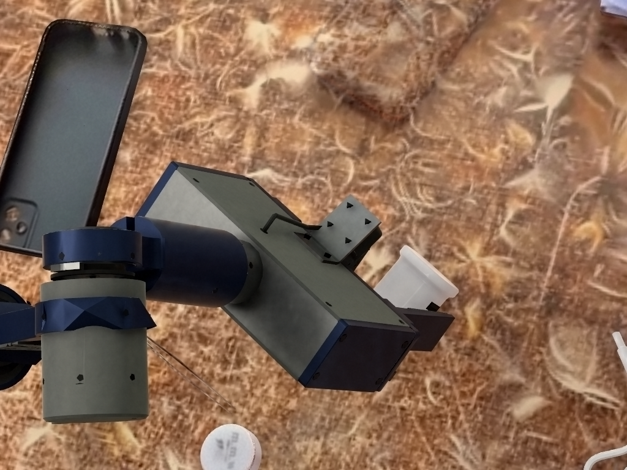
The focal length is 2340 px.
<question>So how far away from us is the black phone case located at 70,145 in this picture? Use metres. Number only.</question>
<answer>1.61</answer>
<question>Is the spot at pixel 613,335 farther from the camera than the spot at pixel 147,384? Reply YES or NO.</question>
<answer>YES</answer>
<question>Depth of the white cable located at 622,451 from the viewer? Use metres. Number only.</question>
<answer>1.40</answer>
<question>Is the spot at pixel 126,277 out past 0.6 m from the camera? Reply YES or NO.</question>
<answer>YES</answer>
<question>how far is the spot at pixel 147,384 from the white cable located at 622,451 in real life
Use metres. Number only.</question>
<answer>0.35</answer>
<question>Is the spot at pixel 89,290 less than 0.5 m out from the lens? Reply YES or NO.</question>
<answer>NO</answer>
<question>What's the z-distance of the spot at pixel 305,316 from the camera? Use metres. Number only.</question>
<answer>1.28</answer>
<question>How far is the spot at pixel 305,322 from where the picture was taken? Use metres. Number only.</question>
<answer>1.28</answer>
